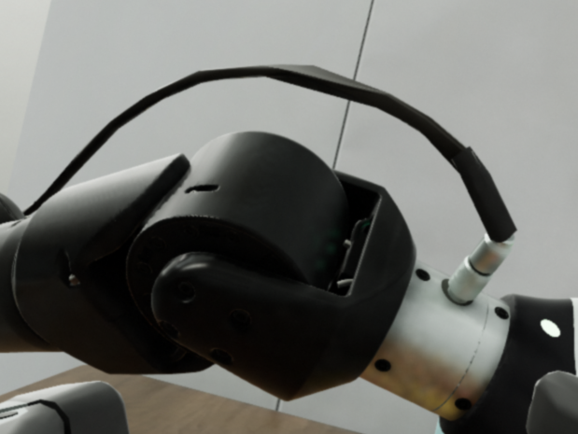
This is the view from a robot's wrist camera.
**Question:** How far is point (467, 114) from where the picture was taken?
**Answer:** ~0.906 metres.

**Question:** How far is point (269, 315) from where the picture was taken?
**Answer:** ~0.232 metres.

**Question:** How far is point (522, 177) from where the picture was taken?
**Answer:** ~0.895 metres.

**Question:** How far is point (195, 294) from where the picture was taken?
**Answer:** ~0.234 metres.

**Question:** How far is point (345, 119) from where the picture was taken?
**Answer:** ~0.923 metres.

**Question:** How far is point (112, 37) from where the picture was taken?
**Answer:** ~0.967 metres.

